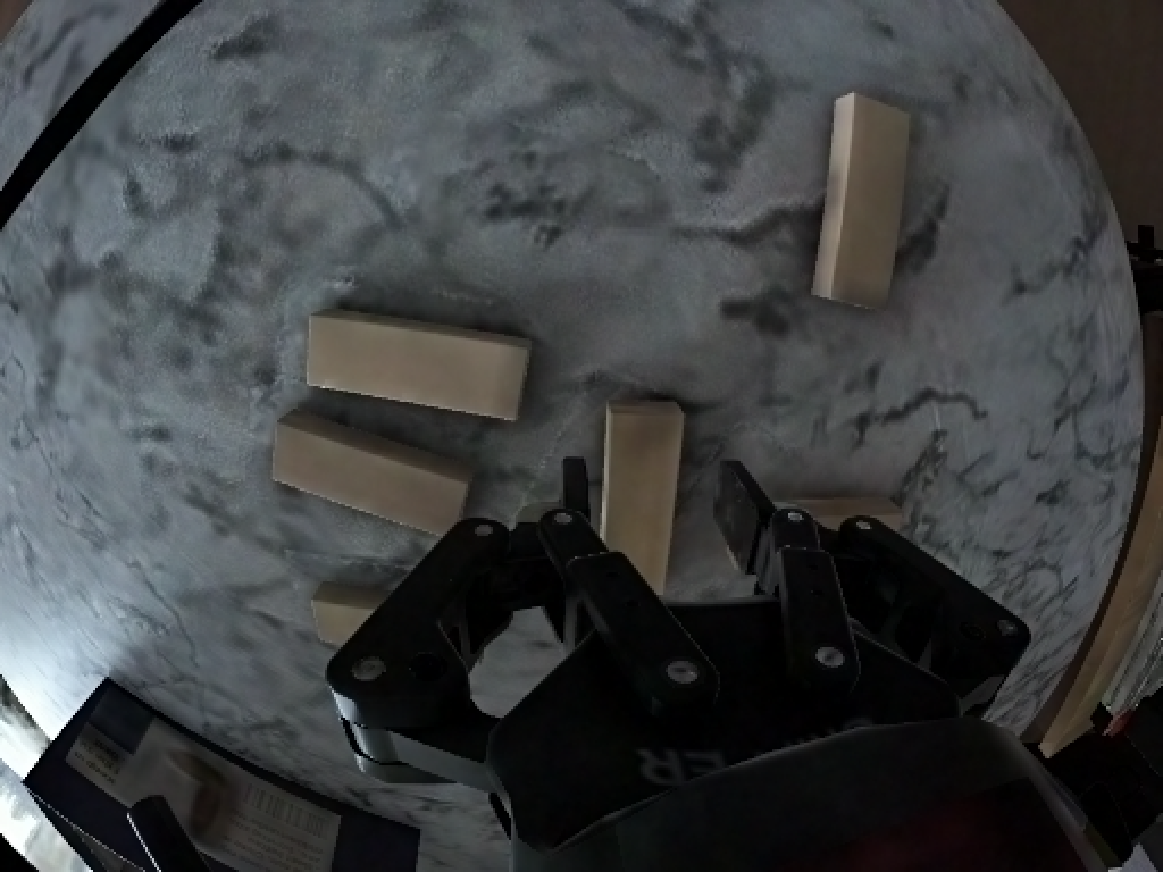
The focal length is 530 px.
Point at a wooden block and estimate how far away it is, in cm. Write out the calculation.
Location: (632, 518)
Edge pixels: (602, 494), (676, 499)
Apparent span = sqrt((676 - 602)^2 + (499 - 494)^2) = 74 px
Physical span: about 2.7 cm
Distance from the camera = focal length * physical span / apparent span = 530 * 2.7 / 74 = 19.3 cm
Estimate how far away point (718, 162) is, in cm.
15.7
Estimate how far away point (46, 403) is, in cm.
17.2
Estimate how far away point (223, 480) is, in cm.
19.1
